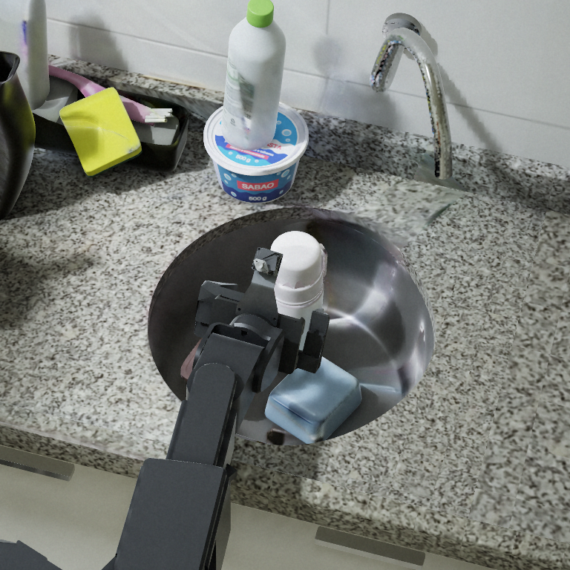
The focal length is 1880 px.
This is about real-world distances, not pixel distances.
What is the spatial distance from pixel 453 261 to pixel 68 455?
51.0 cm

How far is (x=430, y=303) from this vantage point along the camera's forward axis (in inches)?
84.50

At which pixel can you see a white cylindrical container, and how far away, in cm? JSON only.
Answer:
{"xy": [258, 125], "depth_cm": 216.2}

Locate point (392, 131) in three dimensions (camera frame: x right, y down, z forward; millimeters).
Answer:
(128, -183, 2243)

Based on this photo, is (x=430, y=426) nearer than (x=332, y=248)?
Yes

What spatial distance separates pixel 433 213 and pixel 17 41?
527mm

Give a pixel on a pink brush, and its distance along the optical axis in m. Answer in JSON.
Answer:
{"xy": [142, 115], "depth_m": 2.259}

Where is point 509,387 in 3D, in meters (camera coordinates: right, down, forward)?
(0.247, 0.113, 2.067)

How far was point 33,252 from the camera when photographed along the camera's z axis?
7.120ft

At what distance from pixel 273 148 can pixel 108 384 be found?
0.35 metres

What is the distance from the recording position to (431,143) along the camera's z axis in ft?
7.33

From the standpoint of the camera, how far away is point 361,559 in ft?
6.79

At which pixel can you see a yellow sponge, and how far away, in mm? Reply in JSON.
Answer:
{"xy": [93, 138], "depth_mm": 2205}

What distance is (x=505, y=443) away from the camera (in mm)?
2017

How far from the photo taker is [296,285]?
7.005 feet

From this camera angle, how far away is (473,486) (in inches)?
77.90

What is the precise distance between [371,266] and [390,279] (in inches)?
1.17

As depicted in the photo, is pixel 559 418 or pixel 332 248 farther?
pixel 332 248

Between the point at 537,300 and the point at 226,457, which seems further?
the point at 537,300

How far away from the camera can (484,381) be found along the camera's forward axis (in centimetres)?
207.1
